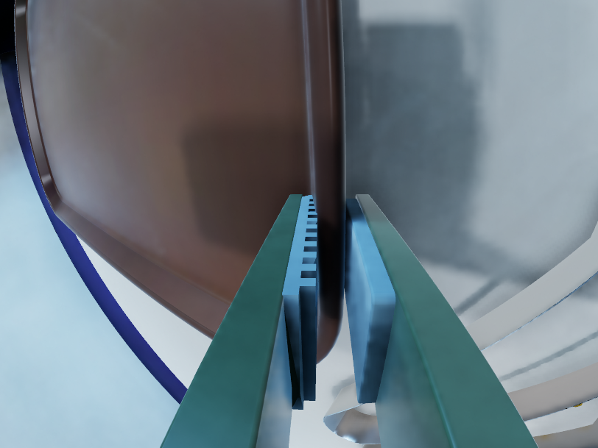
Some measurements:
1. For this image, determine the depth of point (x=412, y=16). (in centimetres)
6.7
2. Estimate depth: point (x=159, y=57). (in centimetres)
9.2
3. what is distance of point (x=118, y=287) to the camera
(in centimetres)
34.5
